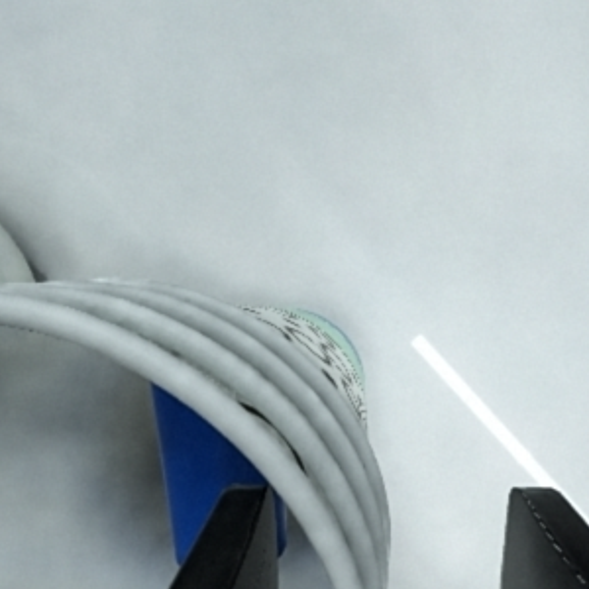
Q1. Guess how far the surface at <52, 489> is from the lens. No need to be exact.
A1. ~11 centimetres.

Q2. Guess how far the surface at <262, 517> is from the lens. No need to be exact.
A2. ~6 centimetres.

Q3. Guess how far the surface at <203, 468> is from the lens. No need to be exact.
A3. ~11 centimetres.

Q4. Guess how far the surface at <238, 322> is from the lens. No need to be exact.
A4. ~8 centimetres.

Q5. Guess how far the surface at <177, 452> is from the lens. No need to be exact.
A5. ~11 centimetres.

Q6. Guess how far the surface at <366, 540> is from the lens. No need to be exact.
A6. ~5 centimetres.

